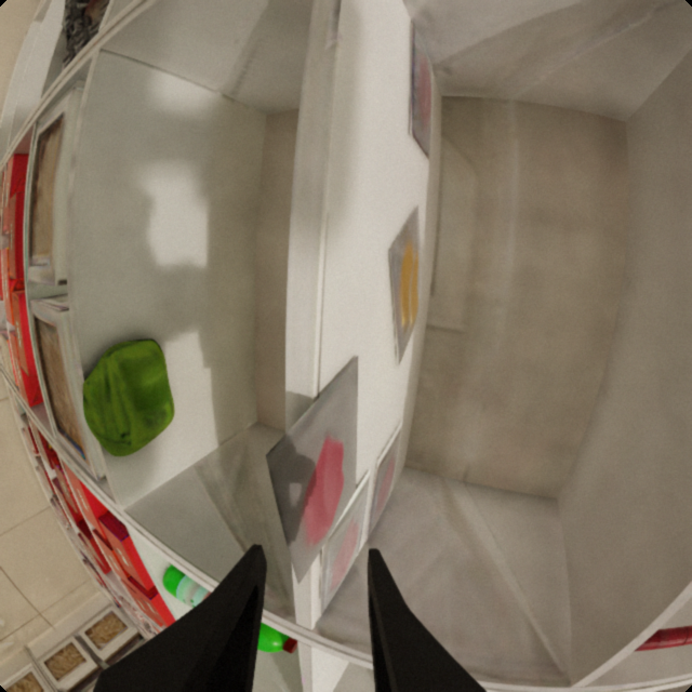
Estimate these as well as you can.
**Question:** Please identify which of the eye mask packet seen at (411, 240) and pixel (217, 433) is nearest the camera.
A) pixel (217, 433) B) the eye mask packet seen at (411, 240)
**Answer:** B

**Question:** Which is at a greater distance from the camera, pixel (175, 282) or the green cloth seen at (124, 393)?
A) pixel (175, 282) B) the green cloth seen at (124, 393)
**Answer:** A

**Question:** Given 19 cm, is pixel (159, 372) nearer the camera than that?
A) No B) Yes
**Answer:** A

**Question:** Figure out whether pixel (193, 90) or pixel (11, 447) is nearer the camera.
A) pixel (193, 90) B) pixel (11, 447)
**Answer:** A

**Question:** Distance from camera: which is greater, pixel (89, 307) or pixel (2, 450)?
A) pixel (89, 307) B) pixel (2, 450)
**Answer:** B

**Question:** Measure the eye mask packet seen at (411, 240) to the green cloth seen at (124, 393), straight line.
A) 41.2 cm B) 28.6 cm C) 19.8 cm
**Answer:** B

**Question:** In three-dimensional space, how far apart are pixel (193, 90) and pixel (159, 372)?
A) 14.3 cm B) 21.6 cm C) 9.5 cm D) 32.4 cm
**Answer:** D

